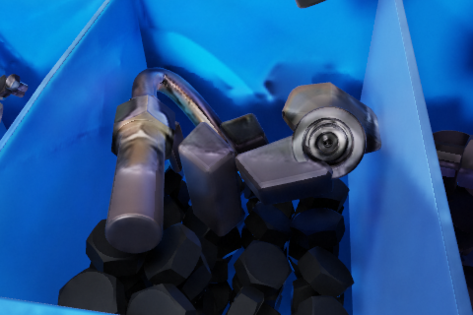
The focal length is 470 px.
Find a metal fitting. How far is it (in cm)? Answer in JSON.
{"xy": [278, 175], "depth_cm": 15.1}
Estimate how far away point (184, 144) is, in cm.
17.1
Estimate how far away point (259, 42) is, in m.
0.215
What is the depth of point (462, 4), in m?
0.185
